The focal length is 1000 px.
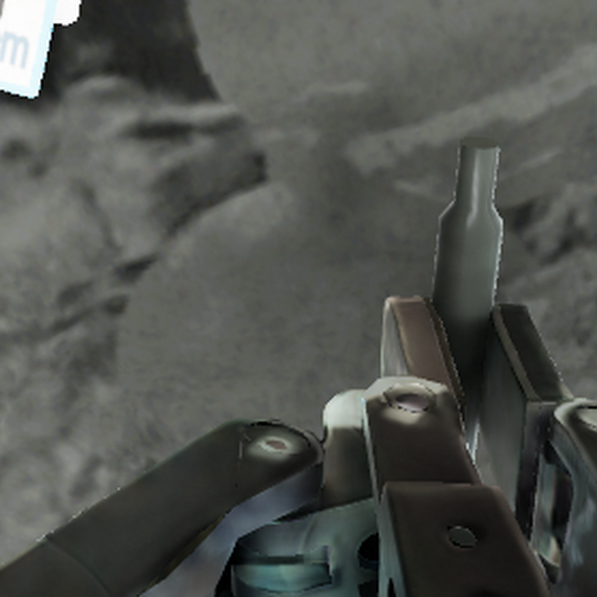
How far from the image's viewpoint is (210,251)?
0.657ft

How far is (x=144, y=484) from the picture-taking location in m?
0.112

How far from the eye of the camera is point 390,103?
186 mm

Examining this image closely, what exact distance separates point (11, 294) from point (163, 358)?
0.112 feet

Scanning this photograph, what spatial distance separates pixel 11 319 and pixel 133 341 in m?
0.025

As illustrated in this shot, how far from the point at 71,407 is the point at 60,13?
0.086 m

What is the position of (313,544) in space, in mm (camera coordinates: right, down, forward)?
(2, 28, 118)

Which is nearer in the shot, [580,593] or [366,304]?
[580,593]

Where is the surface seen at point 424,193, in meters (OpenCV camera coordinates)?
(0.025, -0.021, 0.195)

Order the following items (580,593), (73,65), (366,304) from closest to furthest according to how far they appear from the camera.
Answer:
1. (580,593)
2. (73,65)
3. (366,304)

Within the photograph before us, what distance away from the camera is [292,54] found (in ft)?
0.594

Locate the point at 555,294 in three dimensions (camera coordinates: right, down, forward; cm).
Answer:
(5.2, -0.1, 20.6)

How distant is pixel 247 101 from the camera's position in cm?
18.5

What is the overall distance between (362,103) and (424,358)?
0.203 ft

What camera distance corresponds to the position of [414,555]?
0.289 ft

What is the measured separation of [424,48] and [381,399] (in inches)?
3.34

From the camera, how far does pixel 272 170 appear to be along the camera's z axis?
7.56 inches

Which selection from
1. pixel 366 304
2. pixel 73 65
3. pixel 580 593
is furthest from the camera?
pixel 366 304

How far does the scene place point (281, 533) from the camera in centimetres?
11.6

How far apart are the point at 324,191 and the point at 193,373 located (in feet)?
0.165

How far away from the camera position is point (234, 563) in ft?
0.405
